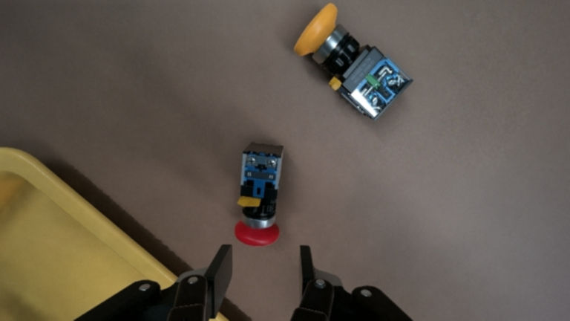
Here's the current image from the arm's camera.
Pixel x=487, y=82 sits 0.204m from the camera.
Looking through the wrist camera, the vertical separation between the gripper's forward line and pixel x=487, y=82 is 0.115m up.
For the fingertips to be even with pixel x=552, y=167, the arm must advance 0.070m.
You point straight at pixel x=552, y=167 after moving 0.235m right and 0.047m up.
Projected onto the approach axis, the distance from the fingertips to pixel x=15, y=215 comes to 0.084m.
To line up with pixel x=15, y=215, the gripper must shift left.
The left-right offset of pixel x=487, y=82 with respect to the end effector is 0.169m right.
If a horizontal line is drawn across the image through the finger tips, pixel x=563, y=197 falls above it.
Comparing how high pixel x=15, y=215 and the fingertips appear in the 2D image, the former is higher.
